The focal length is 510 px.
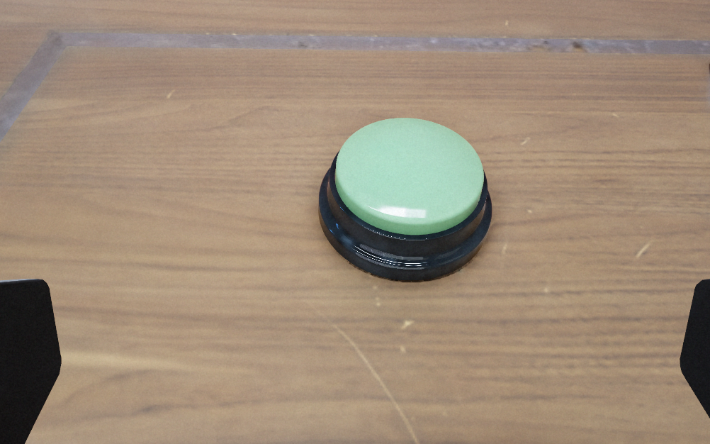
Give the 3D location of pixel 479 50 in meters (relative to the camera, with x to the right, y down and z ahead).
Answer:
(0.089, -0.123, 0.368)

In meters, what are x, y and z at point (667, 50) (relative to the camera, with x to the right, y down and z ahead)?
(0.224, -0.123, 0.373)

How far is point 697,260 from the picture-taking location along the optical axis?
258 mm

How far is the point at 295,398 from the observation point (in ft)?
0.69

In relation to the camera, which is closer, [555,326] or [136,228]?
[555,326]

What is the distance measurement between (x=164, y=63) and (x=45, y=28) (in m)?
0.11

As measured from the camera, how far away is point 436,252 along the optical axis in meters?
0.24

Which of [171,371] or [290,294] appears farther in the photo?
[290,294]

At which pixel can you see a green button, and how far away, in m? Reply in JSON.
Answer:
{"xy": [404, 167], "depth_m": 0.233}

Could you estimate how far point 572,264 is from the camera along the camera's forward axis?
0.25m

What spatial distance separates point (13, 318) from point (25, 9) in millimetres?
433

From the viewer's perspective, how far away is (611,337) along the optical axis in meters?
0.23

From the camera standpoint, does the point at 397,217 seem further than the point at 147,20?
No

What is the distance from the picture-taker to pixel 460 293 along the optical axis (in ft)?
0.79

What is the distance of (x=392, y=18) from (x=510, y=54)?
0.308 ft

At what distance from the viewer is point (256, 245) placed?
10.06 inches

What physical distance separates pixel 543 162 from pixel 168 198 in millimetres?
211

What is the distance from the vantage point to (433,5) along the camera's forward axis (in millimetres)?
407
